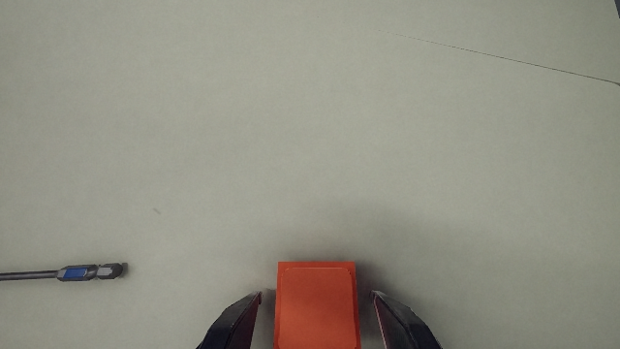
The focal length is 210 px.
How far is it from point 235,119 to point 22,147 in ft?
0.441

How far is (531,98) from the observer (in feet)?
0.464

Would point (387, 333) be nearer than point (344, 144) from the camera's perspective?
Yes

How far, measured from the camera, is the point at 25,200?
12.0cm

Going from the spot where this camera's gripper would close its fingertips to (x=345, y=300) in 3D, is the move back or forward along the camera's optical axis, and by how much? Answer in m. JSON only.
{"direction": "back", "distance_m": 0.019}

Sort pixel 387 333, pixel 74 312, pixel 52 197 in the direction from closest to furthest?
pixel 387 333 → pixel 74 312 → pixel 52 197

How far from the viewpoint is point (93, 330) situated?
0.095 m

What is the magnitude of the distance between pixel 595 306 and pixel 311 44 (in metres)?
0.219

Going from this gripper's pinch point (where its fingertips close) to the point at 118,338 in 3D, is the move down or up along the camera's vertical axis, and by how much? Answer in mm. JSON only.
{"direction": "down", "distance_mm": 19}

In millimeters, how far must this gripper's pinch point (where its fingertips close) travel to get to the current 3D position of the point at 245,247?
42

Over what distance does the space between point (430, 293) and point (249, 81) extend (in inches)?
6.56

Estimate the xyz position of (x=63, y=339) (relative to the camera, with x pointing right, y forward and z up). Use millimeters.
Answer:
(-110, 94, -74)

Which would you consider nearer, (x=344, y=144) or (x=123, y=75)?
(x=344, y=144)

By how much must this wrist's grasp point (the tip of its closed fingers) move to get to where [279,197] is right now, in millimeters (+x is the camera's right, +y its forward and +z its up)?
(-20, 23, 42)

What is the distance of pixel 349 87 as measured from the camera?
0.148m

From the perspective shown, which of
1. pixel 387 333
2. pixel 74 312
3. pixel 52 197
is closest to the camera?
pixel 387 333

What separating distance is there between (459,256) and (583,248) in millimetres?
62

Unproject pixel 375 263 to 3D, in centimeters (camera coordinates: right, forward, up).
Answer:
(3.2, 10.4, -4.4)

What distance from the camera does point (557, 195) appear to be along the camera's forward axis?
0.379 ft

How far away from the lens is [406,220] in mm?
112

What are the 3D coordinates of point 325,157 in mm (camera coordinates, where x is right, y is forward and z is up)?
(9, 127, 10)

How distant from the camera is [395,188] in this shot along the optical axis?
119 mm

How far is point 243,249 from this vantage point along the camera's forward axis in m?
0.107

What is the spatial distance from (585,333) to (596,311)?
1.2 cm

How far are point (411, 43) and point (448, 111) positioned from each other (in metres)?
0.068

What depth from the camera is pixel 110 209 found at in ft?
0.383
